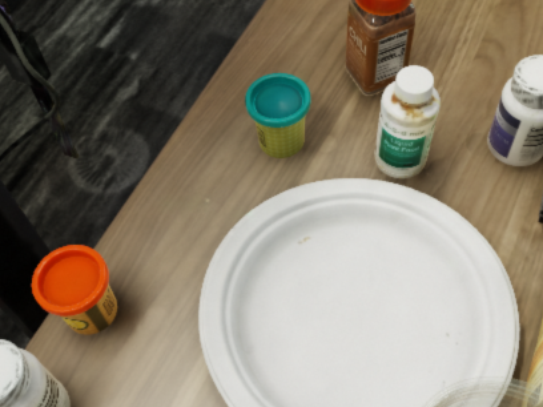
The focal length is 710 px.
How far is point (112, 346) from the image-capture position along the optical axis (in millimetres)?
507

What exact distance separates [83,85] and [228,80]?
155.9cm

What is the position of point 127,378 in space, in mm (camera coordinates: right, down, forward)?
(-101, 123, 494)

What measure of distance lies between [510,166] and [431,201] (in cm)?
8.5

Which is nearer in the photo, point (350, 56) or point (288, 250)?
point (288, 250)

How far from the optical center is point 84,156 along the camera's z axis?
194.8 cm

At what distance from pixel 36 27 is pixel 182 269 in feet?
6.317

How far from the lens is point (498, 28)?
0.651 metres

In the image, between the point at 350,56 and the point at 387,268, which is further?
the point at 350,56

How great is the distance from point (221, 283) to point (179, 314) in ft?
0.142

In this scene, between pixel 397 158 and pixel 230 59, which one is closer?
pixel 397 158

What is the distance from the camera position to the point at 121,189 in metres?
1.881

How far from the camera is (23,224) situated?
0.912m

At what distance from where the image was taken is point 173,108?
2.020 metres

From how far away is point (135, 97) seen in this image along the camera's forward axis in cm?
205.1

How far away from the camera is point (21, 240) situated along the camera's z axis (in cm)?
92.2

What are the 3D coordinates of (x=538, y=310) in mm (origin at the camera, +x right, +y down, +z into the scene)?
(189, 76, 502)

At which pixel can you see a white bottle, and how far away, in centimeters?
[395, 123], 51.2 centimeters
